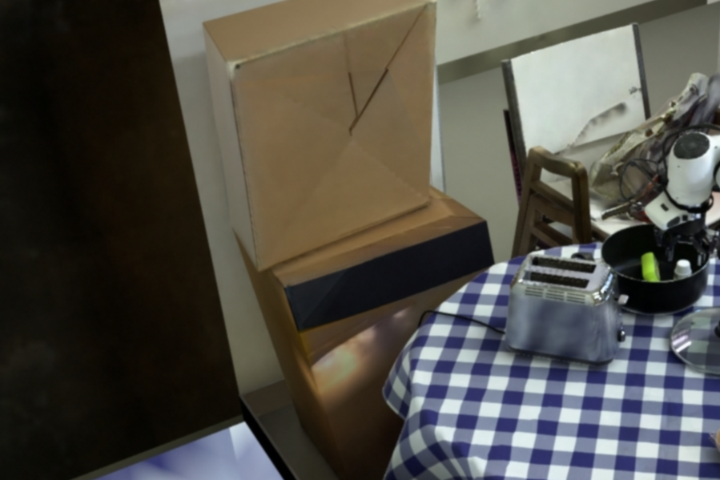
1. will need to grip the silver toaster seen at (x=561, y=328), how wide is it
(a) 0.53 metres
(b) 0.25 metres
(b)
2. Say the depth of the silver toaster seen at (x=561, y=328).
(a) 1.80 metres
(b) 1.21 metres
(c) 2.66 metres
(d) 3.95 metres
(c)
